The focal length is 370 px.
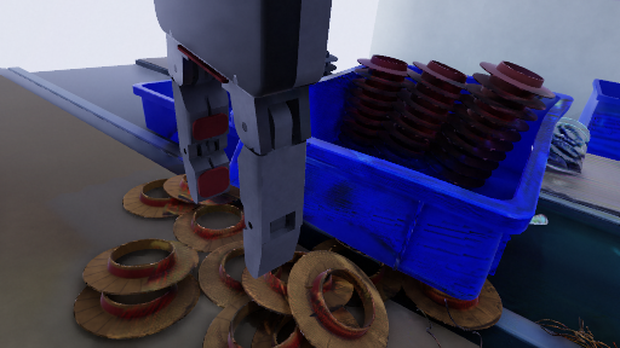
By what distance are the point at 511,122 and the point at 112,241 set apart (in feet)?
2.212

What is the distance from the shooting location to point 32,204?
0.580 metres

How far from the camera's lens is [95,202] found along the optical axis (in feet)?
1.981

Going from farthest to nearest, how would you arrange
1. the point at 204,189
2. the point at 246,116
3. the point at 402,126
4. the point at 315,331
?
1. the point at 402,126
2. the point at 315,331
3. the point at 204,189
4. the point at 246,116

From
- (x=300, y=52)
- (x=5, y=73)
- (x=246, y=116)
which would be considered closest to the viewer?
(x=300, y=52)

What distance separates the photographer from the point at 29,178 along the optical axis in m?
0.649

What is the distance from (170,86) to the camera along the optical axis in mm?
1001

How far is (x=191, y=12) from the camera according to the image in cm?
21.7

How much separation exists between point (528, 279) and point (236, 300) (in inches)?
17.79

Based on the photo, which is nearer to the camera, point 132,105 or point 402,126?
point 402,126

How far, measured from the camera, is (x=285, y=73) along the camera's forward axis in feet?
0.606

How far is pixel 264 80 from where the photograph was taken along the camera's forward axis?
0.589ft

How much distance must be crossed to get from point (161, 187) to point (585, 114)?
6.120 feet

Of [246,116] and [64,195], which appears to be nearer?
[246,116]

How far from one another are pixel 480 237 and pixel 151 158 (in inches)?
25.42

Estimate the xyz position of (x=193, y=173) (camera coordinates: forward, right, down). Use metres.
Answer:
(0.331, -0.105, -0.001)

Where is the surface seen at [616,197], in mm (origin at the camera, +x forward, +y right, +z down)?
(841, 699, 54)

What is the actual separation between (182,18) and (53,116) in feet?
2.909

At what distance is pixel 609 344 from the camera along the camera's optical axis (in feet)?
1.566

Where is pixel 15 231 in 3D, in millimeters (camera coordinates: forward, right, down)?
(519, -415, 81)

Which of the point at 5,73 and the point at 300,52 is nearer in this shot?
the point at 300,52

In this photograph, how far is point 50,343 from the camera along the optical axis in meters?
0.372

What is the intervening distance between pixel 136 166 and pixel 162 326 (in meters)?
0.420
